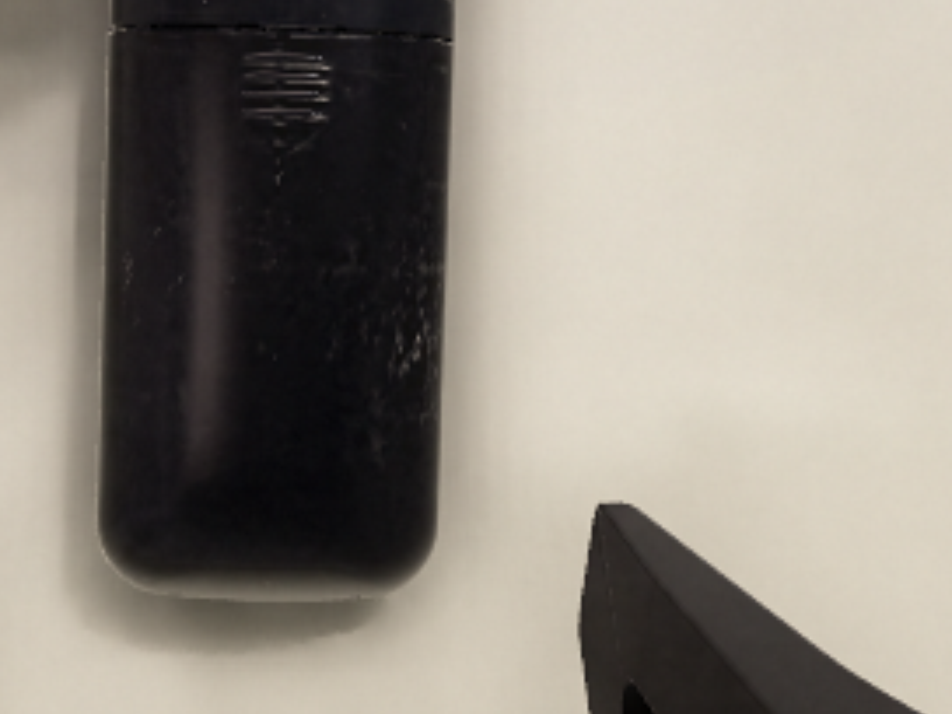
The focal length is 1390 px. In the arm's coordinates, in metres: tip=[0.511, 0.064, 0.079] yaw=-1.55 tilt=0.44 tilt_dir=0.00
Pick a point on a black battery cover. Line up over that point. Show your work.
Black battery cover: at (211, 432)
Spot straight below the gripper: (275, 487)
Offset right in the image ~ -0.007 m
Offset up in the image ~ 0.005 m
Image right, in the arm's axes = (cos(yaw), sin(yaw)) = (cos(-1.55), sin(-1.55)) = (0.021, -1.000)
Image up, in the arm's axes = (-sin(yaw), cos(yaw)) = (1.000, 0.021)
Move = offset right * image right + offset up * image up = -0.007 * (0.021, -1.000) + 0.005 * (1.000, 0.021) = (0.005, 0.007) m
Goal = tip + move = (0.511, 0.064) + (0.005, 0.007) = (0.516, 0.071) m
Distance to move = sqrt(0.005**2 + 0.007**2) = 0.009 m
Lined up to begin with (within 0.02 m)? 0.009 < 0.02, so yes
